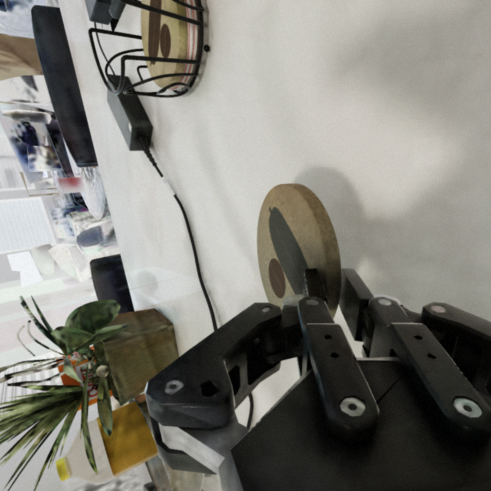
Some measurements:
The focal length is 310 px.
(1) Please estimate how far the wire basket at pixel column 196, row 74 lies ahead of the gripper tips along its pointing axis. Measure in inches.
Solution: About 9.0 in.
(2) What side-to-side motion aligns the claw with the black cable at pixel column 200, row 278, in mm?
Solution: Left by 132 mm.
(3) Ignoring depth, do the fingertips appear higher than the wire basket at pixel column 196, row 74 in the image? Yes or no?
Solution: No.
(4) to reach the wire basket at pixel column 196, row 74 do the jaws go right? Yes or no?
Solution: No.
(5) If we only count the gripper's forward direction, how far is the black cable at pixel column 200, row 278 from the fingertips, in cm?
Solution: About 26.0 cm.
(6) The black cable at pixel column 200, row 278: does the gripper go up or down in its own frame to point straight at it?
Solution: Down.
